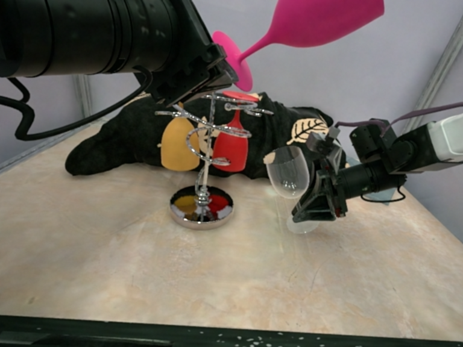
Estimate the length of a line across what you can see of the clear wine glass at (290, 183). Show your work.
Physical size ~ 12.6 cm
Edge pixels: (282, 147), (297, 209)
Size in pixels = sqrt((297 - 282)**2 + (209 - 147)**2) = 64 px
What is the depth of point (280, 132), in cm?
65.5
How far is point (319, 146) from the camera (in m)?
0.387
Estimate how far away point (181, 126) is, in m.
0.485
